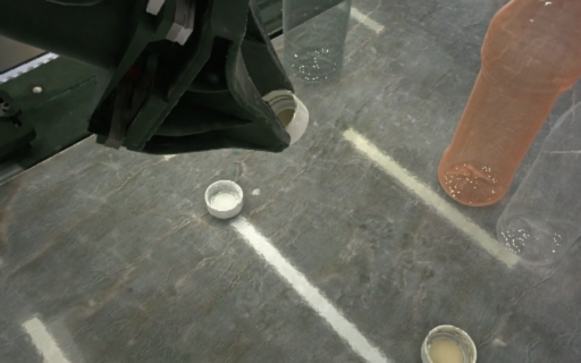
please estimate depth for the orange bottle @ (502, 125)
0.379 meters
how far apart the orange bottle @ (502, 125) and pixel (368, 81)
0.200 meters
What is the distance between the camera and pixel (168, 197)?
0.461 meters
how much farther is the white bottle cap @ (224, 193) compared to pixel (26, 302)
0.062 meters
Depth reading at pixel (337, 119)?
0.521 meters
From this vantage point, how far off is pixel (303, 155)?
0.493 meters
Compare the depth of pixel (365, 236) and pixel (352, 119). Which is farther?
Pixel (352, 119)
